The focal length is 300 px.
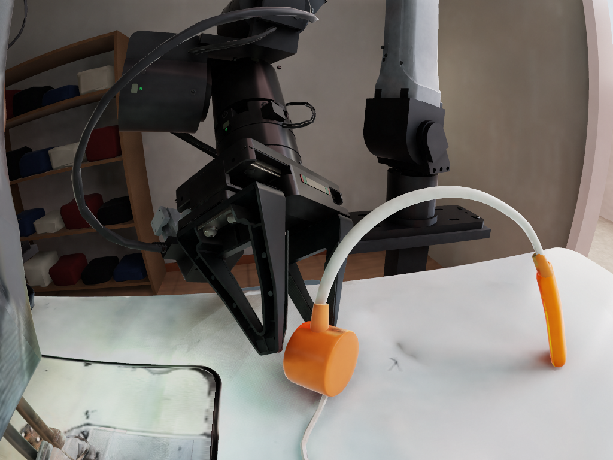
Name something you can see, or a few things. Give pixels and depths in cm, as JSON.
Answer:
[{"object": "orange gooseneck sewing lamp", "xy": [323, 371], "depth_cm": 13.9}]

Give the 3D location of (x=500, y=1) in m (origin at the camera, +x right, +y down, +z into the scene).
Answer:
(0.993, -1.171, 1.016)

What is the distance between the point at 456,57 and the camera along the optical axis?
149.6 cm

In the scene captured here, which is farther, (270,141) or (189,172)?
(189,172)

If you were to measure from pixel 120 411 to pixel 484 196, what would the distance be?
0.246 metres

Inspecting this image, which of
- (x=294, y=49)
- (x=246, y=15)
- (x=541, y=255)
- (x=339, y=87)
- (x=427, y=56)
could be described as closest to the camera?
(x=246, y=15)

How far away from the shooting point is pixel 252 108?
0.187m

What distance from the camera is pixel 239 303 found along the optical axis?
0.152 metres

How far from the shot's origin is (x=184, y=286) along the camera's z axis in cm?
189.6

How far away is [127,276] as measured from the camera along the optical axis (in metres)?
1.725

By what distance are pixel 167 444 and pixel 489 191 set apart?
176.2cm

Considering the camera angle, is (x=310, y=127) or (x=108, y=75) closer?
(x=108, y=75)

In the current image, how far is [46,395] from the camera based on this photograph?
0.131m

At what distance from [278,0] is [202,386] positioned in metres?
0.255

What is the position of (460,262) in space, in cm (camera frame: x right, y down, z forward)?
(100.2, 21.2, 179.4)

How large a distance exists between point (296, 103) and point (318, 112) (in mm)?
1810

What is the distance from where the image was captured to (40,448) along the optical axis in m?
0.064

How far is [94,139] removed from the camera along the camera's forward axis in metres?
1.389
